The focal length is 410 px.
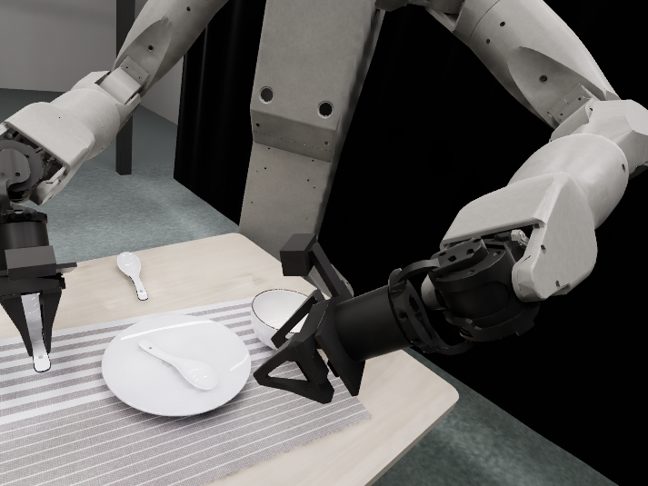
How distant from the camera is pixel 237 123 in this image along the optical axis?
1887 millimetres

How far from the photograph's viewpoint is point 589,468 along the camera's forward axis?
1472mm

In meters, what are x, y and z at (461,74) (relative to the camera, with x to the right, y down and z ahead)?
(0.363, -0.457, 1.199)

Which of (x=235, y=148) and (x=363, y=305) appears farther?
(x=235, y=148)

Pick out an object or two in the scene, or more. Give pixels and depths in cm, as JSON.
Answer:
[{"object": "white plate", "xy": [124, 368], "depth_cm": 52.2}, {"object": "white ceramic spoon", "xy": [134, 266], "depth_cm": 74.3}]

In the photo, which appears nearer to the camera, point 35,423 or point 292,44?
point 35,423

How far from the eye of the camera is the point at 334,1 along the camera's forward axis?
2.424 feet

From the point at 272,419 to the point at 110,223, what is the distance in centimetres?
195.8

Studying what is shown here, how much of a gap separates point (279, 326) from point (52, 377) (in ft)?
1.116

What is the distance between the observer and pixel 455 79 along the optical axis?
3.967 feet

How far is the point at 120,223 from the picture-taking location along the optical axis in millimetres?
2146

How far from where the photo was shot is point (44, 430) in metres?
0.424

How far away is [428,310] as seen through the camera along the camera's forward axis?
4.568 feet

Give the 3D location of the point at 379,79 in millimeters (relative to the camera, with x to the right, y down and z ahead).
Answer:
(169, -526, 1393)

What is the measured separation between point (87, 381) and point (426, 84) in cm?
118.9

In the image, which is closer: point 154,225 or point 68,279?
point 68,279

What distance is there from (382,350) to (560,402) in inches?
41.23

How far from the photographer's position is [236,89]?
6.050 ft
